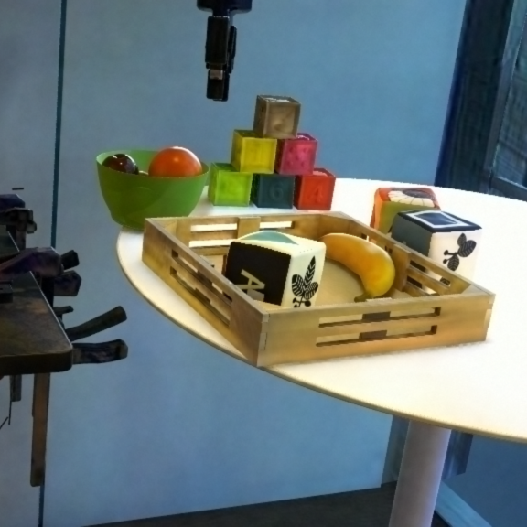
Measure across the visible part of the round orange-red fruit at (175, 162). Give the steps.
Actual span: about 6.4 cm
Edge pixels: (151, 162), (200, 162)
Span in the image = 200 - 151 = 49 px
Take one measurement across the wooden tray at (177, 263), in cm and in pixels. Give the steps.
Actual span: about 32.2 cm
Edge pixels: (176, 293), (473, 282)
Span in the image = sqrt((473 - 176)^2 + (293 - 282)^2) = 297 px
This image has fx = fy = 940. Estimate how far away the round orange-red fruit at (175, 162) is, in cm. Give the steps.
Depth = focal length * actual span / span in the image = 940 * 6.4 / 49 = 122.8 cm
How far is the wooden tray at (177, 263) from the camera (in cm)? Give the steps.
Depth = focal length * actual span / span in the image = 940 * 32.2 / 297 = 101.9 cm
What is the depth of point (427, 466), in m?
1.306
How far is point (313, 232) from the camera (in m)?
1.228
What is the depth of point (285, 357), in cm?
90.4
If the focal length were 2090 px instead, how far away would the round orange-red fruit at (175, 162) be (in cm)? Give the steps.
Depth = focal length * actual span / span in the image = 2090 * 6.4 / 49 = 273.0 cm
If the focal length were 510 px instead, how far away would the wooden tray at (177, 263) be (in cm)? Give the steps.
Depth = focal length * actual span / span in the image = 510 * 32.2 / 297 = 55.3 cm
